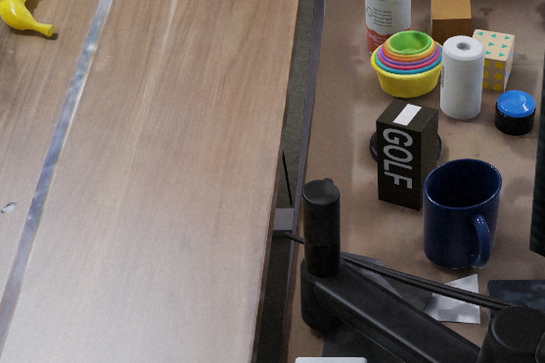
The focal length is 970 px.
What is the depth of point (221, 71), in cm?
123.4
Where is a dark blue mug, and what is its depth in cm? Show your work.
Pixel: (447, 219)
Opposite edges: (462, 158), (462, 267)
Apparent span = 267 − 158 = 109 px
Physical span ≈ 11.9 cm
Distance from the camera = focal length × physical span / apparent span = 970 × 11.9 / 109 = 105.9 cm
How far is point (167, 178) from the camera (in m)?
1.11
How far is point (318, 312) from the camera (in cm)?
99.0
